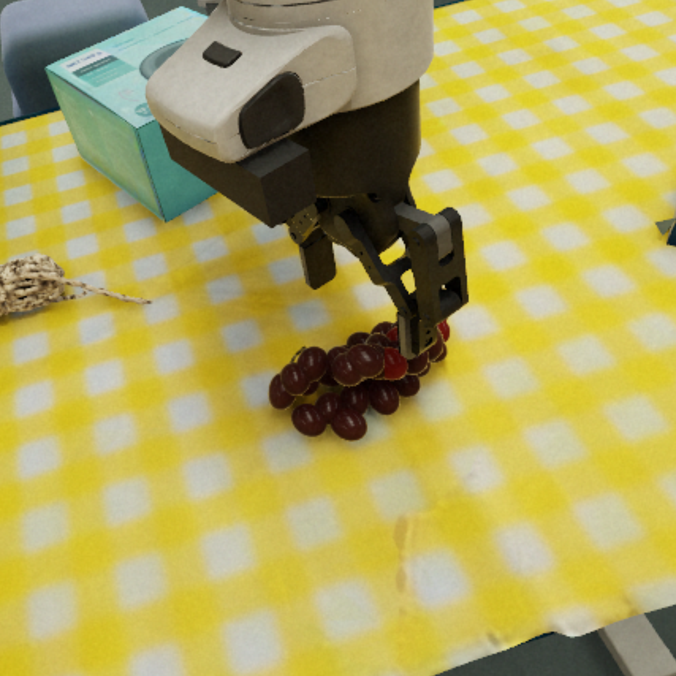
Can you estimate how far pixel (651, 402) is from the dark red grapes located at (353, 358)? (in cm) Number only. 19.5
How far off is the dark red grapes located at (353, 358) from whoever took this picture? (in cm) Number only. 41.4
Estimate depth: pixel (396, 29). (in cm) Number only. 27.7
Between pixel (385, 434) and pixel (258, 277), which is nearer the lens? pixel (385, 434)
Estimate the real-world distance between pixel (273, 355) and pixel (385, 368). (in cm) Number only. 9.9
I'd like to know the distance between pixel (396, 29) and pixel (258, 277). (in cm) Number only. 29.3
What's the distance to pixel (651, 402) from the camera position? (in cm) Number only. 45.2
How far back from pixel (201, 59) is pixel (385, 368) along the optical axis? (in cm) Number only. 14.5
